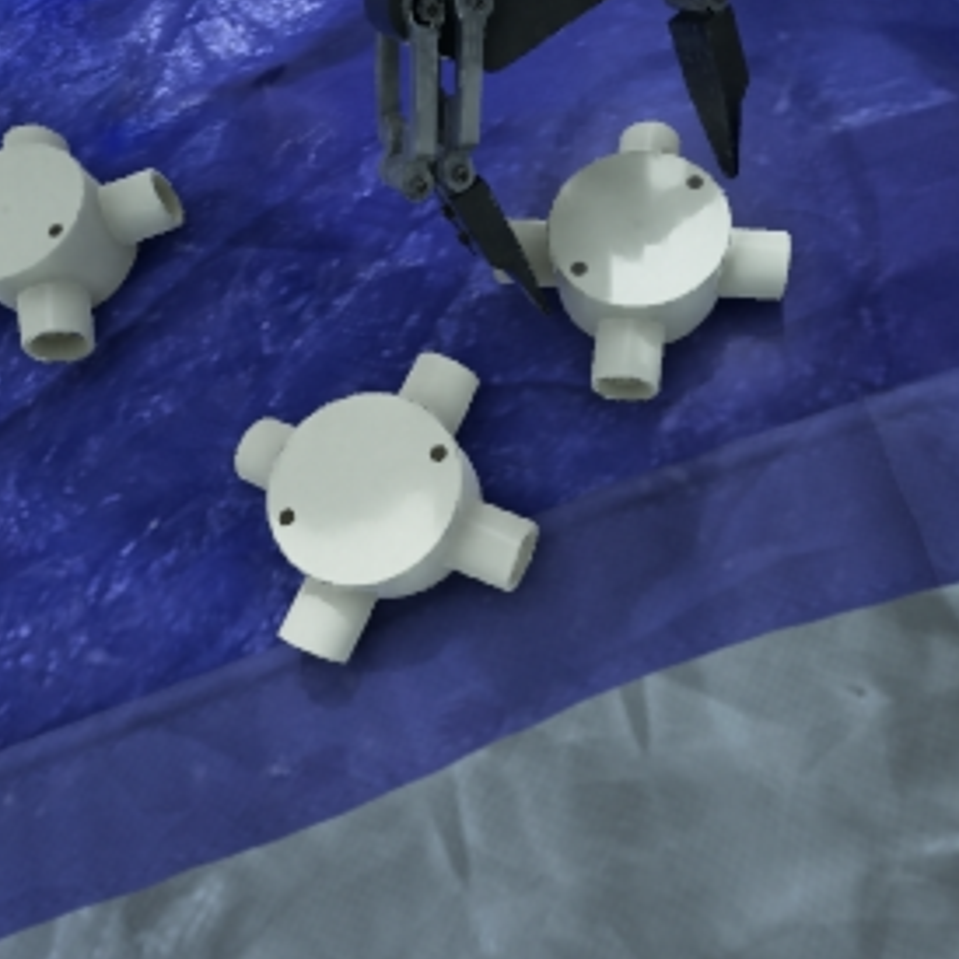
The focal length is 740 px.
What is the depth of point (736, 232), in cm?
27.3
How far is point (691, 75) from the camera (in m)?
0.261
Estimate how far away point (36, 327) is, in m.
0.290
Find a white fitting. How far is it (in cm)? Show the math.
Position in the image: (614, 225)
Endpoints: (581, 172), (699, 322)
Size in pixels = √((699 − 581)² + (322 − 172)²) = 191 px
Real size ≈ 7.1 cm
Distance = focal length × real size ÷ size in pixels = 740 × 7.1 ÷ 191 = 27.5 cm
